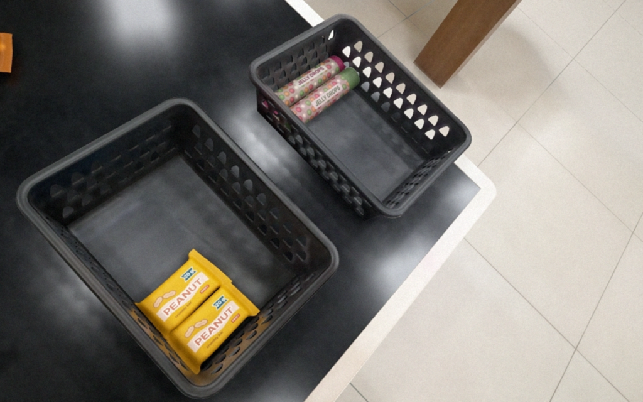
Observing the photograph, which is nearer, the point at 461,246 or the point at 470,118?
the point at 461,246

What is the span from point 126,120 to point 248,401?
0.903 feet

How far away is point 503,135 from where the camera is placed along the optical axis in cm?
178.2

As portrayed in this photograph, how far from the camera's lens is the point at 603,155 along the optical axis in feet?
6.325

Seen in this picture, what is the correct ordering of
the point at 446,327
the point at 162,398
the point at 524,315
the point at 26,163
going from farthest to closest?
the point at 524,315
the point at 446,327
the point at 26,163
the point at 162,398

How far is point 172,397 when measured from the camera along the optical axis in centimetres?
34.8

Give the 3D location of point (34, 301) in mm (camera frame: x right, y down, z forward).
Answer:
(-217, 76, 346)

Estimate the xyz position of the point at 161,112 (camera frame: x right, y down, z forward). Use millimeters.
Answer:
(-131, -72, 375)

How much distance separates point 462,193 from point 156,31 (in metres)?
0.379

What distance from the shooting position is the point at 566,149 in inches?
73.52

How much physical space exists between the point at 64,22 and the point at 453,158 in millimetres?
408

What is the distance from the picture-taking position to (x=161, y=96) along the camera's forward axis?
45.3 centimetres

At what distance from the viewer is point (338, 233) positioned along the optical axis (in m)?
0.452

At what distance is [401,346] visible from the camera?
4.221 ft

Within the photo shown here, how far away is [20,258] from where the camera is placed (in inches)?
13.96

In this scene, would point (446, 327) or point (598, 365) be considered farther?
point (598, 365)

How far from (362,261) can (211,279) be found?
0.147 metres
